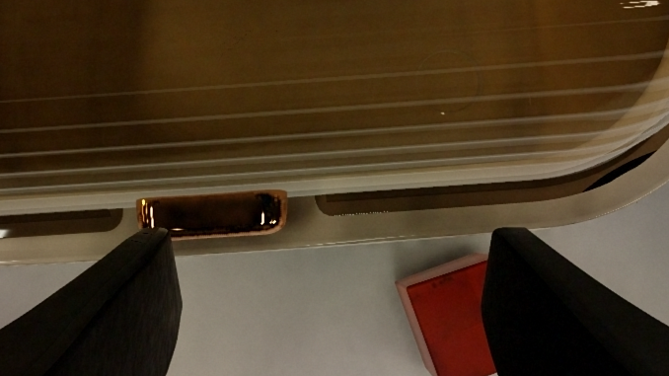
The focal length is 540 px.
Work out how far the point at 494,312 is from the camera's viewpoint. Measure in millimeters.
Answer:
I'd estimate 104 mm.
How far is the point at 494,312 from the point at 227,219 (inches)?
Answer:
~3.1 in
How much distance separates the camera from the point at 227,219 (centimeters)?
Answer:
Somewhere near 15.2 cm.
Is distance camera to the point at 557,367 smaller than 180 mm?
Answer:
Yes.
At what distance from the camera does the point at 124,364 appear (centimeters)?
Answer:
Estimated at 8.3 cm.
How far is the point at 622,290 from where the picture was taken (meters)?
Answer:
Roughly 0.300 m.
